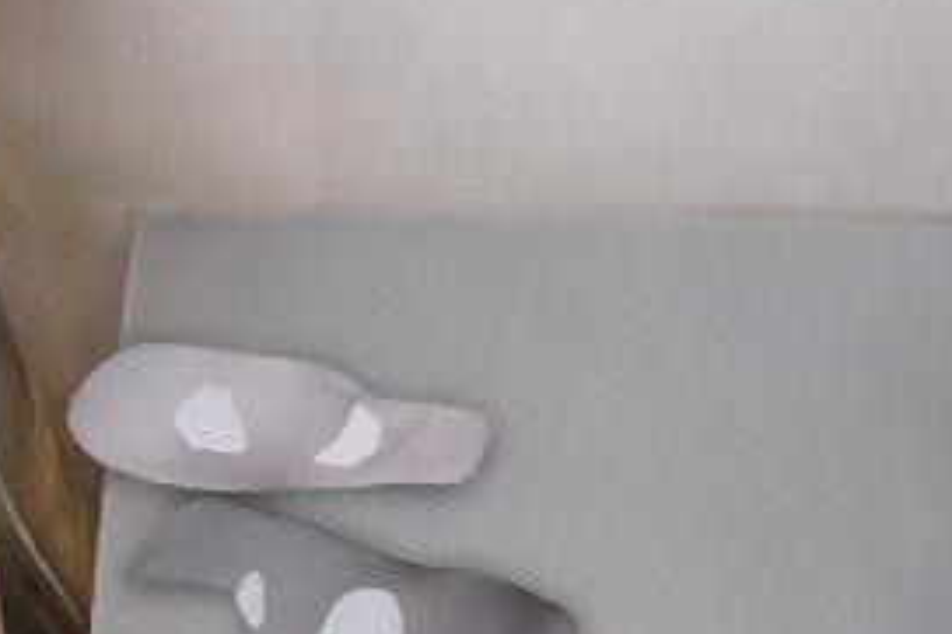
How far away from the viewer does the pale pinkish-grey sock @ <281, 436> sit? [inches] Roughly 16.9 inches.
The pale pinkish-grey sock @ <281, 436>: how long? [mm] Roughly 161 millimeters.
